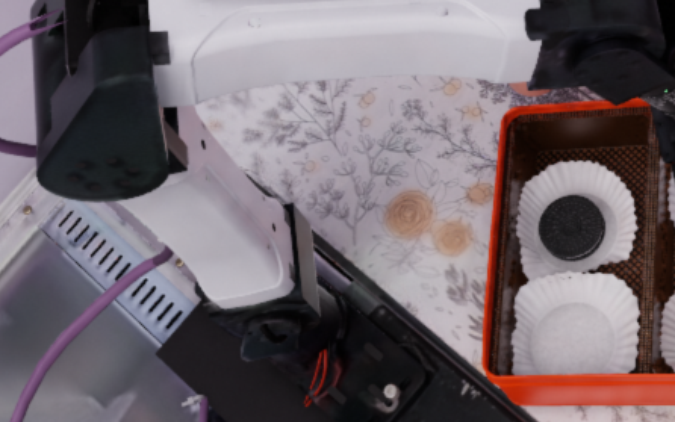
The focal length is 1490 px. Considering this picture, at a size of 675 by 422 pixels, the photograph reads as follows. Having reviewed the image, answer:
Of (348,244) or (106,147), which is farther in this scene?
(348,244)

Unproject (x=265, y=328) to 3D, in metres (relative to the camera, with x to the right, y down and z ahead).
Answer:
(-0.046, 0.077, 0.971)

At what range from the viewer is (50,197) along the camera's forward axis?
4.087 feet

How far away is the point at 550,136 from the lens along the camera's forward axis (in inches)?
41.77

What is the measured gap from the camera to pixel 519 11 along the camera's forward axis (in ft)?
2.269

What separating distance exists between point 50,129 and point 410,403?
1.327 ft

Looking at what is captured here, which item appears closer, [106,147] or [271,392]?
[106,147]

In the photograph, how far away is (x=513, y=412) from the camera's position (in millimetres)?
1027

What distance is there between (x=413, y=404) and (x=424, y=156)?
0.634 feet

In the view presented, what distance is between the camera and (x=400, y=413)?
104.3 cm

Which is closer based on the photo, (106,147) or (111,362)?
(106,147)

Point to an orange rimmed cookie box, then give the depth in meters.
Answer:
[627,387], 0.952 meters

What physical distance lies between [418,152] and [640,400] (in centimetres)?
26.9

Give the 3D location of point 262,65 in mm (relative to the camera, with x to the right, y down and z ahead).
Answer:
(-34, -67, 704)

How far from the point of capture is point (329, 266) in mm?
1119

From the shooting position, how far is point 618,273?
1.024 m

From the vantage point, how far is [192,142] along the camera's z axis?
2.645 ft

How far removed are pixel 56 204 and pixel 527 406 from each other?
0.445 metres
